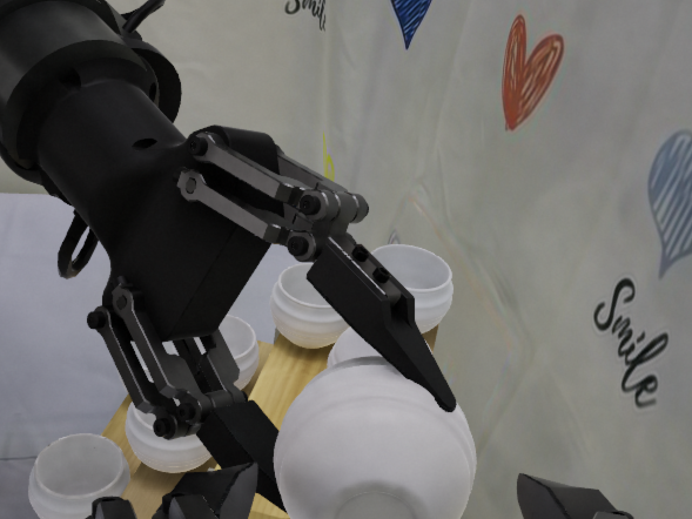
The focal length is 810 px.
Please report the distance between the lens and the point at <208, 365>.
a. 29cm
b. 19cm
a

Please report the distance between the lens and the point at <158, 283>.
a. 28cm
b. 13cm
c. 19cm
a

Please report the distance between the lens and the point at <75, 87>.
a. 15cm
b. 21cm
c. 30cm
c

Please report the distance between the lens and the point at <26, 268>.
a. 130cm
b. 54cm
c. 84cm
c

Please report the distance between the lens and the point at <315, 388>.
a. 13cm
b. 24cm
b

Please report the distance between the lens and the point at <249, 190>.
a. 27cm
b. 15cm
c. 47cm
a

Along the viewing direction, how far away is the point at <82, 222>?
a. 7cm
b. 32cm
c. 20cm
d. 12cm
b

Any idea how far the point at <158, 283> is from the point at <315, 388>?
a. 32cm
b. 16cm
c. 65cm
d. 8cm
d

